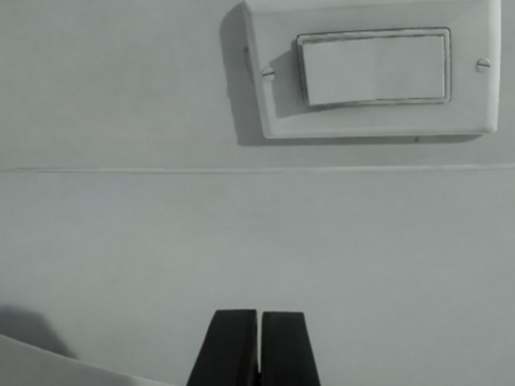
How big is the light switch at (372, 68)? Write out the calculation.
Physical span ≈ 6.1 cm
Endpoints: (305, 72), (444, 65)
Apparent span = √((444 - 305)² + (72 - 65)²) = 139 px
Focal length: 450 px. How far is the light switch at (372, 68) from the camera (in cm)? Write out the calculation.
Distance = focal length · physical span / apparent span = 450 · 6.1 / 139 = 19.7 cm
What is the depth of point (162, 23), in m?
0.211
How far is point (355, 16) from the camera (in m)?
0.180
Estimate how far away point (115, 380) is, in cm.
10.8
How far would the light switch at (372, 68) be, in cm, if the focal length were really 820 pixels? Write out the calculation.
Distance = focal length · physical span / apparent span = 820 · 6.1 / 139 = 36.0 cm
